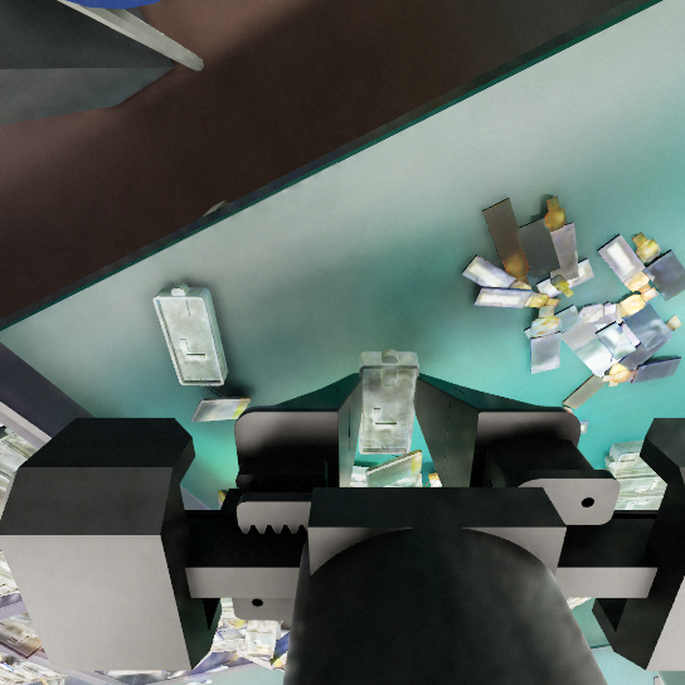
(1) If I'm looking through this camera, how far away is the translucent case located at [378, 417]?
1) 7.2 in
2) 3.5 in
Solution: 1)
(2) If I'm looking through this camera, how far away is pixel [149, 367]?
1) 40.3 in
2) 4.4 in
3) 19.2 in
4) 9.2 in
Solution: 4)
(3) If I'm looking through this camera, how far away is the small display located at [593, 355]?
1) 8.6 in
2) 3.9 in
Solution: 1)
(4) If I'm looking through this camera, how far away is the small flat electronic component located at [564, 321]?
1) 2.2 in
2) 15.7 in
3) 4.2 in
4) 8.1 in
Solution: 4)
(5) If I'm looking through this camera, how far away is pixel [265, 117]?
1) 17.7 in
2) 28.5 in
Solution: 2)
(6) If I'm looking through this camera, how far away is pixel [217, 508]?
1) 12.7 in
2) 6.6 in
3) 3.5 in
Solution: 1)
